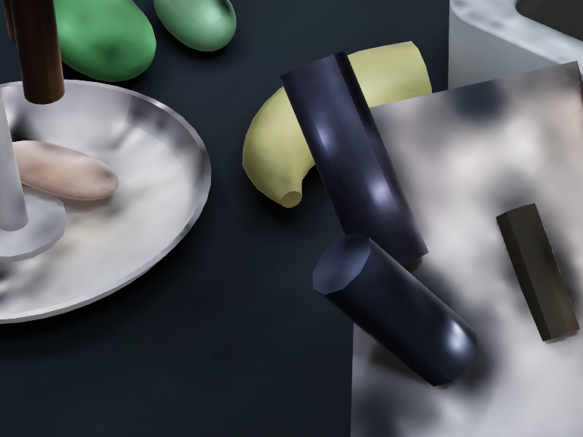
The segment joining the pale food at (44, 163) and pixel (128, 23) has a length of 8.4 cm.
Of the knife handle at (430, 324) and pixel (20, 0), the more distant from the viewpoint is pixel (20, 0).
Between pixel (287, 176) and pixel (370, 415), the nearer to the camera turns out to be pixel (370, 415).
